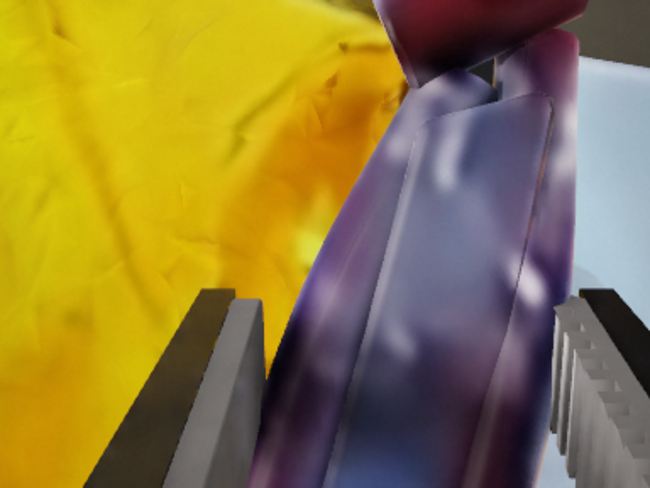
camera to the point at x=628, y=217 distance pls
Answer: 12.9 inches.
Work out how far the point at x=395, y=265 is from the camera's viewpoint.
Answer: 3.4 inches.
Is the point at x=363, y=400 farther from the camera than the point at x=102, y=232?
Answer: Nope.
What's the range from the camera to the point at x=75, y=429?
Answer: 10.9 inches.
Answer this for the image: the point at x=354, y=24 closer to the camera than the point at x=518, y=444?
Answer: Nope.
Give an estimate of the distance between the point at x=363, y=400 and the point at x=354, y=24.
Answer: 9.7 inches.
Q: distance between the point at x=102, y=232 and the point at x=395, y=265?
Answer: 8.1 inches.
